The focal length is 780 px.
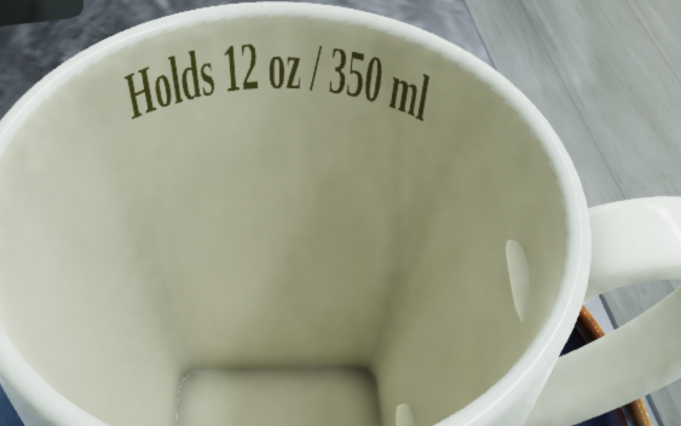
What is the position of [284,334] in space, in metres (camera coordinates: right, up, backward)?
(-0.014, -0.032, -0.201)

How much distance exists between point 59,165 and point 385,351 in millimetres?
99

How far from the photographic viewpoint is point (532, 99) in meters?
1.57

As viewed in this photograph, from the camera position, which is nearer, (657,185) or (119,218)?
(119,218)

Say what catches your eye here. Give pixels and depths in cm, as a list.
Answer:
- cream mug (229, 338): 20.0 cm

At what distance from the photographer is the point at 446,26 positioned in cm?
35.6

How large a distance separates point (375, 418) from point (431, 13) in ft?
0.71

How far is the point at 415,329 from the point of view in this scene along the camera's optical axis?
0.597 ft

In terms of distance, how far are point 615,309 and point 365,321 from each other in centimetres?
117.2

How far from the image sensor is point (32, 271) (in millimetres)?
127

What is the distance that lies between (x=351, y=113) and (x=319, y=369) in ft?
0.27

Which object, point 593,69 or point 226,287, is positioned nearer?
point 226,287

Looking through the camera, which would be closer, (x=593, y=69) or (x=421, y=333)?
(x=421, y=333)

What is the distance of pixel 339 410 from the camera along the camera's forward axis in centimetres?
20.2

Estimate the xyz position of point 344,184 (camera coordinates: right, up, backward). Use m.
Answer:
(0.001, 0.006, -0.170)

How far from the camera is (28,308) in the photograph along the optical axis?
12.4cm

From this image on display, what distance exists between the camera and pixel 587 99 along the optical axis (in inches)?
62.06

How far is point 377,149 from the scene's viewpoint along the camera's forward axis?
0.16 m
